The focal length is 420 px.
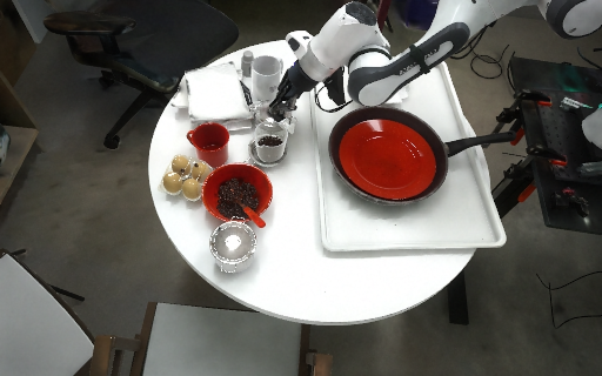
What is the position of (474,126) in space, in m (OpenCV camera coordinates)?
(0.914, -0.325, 2.207)

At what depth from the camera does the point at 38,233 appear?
1.678 metres

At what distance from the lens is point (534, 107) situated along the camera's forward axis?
117.9cm

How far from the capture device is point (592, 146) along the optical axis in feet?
3.461

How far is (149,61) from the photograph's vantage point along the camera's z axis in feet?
5.021

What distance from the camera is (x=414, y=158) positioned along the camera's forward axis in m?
1.128

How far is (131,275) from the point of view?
1.622 metres

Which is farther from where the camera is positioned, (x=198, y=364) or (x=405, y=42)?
(x=405, y=42)

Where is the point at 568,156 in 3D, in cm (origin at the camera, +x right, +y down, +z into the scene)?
(69.1, -8.1, 108.2)

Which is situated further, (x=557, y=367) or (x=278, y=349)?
(x=557, y=367)

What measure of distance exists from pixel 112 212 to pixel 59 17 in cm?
76.3

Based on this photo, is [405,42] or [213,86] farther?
[405,42]

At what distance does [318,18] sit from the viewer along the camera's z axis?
2.564 m

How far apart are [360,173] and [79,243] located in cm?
122.0

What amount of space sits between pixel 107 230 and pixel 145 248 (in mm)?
178

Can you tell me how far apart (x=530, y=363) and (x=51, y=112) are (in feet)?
7.687

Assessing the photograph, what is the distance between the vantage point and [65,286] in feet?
5.177
